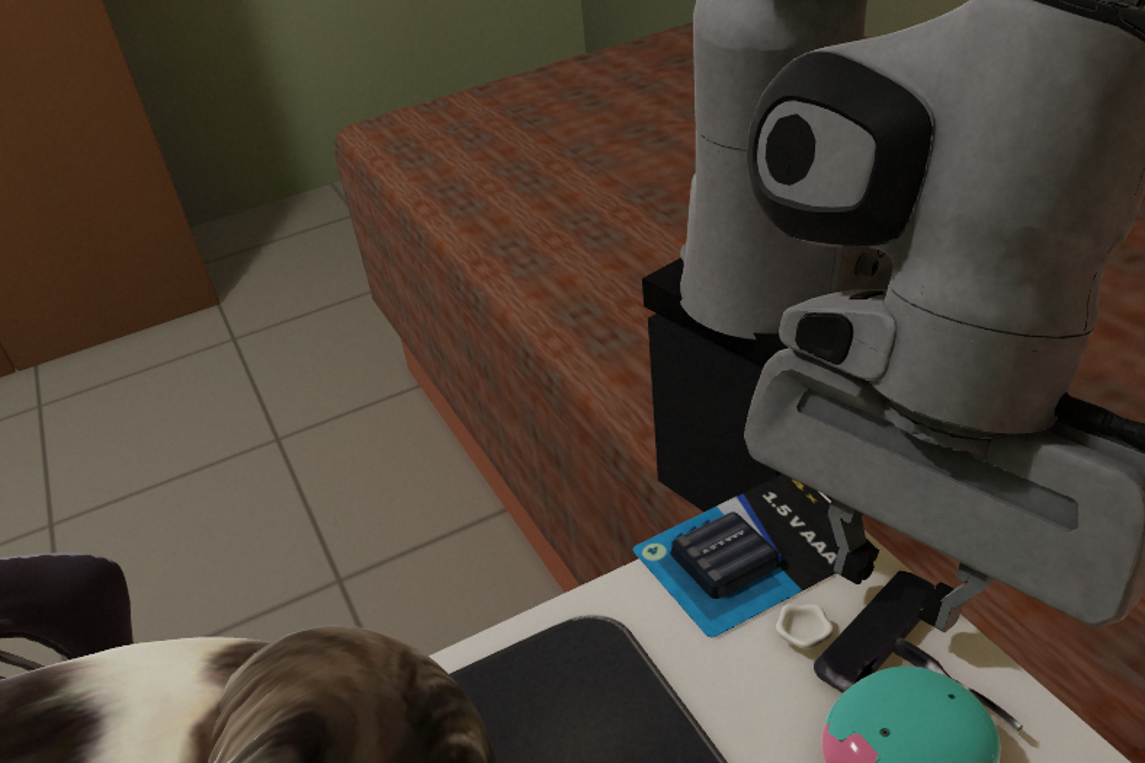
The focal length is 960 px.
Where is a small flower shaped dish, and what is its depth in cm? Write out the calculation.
Position in the image: (795, 625)
Endpoints: (775, 626), (832, 626)
Apparent size = 832 − 775 = 57 px
Real size ≈ 3.0 cm
Distance from the camera = focal length × real size / apparent size = 960 × 3.0 / 57 = 50.5 cm
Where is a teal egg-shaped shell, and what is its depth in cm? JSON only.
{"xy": [926, 737], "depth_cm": 43.2}
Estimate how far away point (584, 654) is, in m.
0.530
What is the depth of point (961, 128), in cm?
39.3
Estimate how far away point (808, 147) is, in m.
0.441
